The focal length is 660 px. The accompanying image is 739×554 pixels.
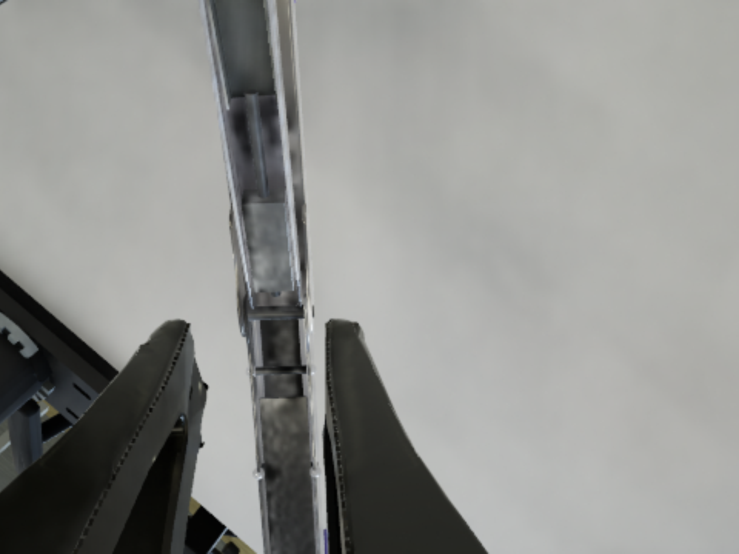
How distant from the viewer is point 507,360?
0.24 metres

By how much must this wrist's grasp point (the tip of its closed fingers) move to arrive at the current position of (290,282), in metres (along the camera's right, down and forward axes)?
(0.000, -0.010, 0.038)

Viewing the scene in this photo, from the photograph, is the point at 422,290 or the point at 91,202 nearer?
the point at 422,290

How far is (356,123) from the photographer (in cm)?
21.0

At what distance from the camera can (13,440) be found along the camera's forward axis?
913mm

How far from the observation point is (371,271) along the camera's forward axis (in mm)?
245

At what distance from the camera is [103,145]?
27.7cm

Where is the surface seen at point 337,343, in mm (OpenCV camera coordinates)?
(-5, 10, 95)

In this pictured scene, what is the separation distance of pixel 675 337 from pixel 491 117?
0.279ft

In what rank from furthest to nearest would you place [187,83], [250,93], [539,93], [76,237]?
1. [76,237]
2. [187,83]
3. [539,93]
4. [250,93]

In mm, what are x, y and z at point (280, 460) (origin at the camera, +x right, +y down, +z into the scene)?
(-22, 45, 160)

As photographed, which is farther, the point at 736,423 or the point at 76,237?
the point at 76,237

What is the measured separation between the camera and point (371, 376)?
0.09 meters

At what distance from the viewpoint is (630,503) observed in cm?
25.2

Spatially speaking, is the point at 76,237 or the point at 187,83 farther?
the point at 76,237

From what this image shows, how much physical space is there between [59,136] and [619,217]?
23.6cm

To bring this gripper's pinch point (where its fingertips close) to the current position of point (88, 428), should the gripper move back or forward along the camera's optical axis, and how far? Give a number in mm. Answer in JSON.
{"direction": "back", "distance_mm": 32}

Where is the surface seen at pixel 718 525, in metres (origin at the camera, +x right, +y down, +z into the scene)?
(0.120, 0.086, 0.237)

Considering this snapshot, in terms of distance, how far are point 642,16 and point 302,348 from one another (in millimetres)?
110

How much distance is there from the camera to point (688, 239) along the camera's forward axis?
7.16 inches

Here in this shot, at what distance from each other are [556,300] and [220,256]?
143mm

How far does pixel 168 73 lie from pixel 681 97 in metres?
0.17

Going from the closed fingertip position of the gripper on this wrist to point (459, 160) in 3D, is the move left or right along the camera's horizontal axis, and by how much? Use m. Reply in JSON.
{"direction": "right", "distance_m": 0.044}

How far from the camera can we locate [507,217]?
0.670 ft

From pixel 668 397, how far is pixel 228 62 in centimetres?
17.3

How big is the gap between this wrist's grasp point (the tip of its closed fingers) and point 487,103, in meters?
0.11

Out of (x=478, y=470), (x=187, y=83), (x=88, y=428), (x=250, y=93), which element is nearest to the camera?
(x=88, y=428)
